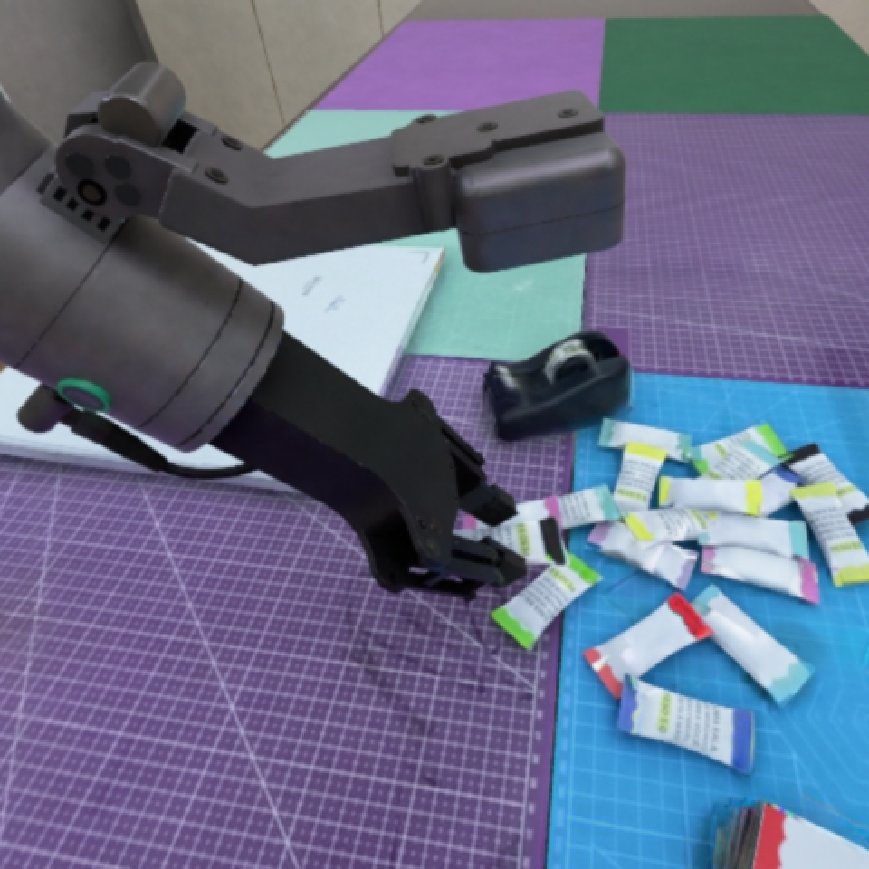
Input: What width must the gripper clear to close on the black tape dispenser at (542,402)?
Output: The black tape dispenser at (542,402) is roughly 6.1cm across.
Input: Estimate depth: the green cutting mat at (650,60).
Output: The z-distance from the camera to the green cutting mat at (650,60) is 104.6cm.
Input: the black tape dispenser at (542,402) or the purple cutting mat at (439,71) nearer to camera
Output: In this photo, of the black tape dispenser at (542,402) and the purple cutting mat at (439,71), the one closer to the camera is the black tape dispenser.
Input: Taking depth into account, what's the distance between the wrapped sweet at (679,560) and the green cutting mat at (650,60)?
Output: The distance of the wrapped sweet at (679,560) from the green cutting mat at (650,60) is about 103.8cm.
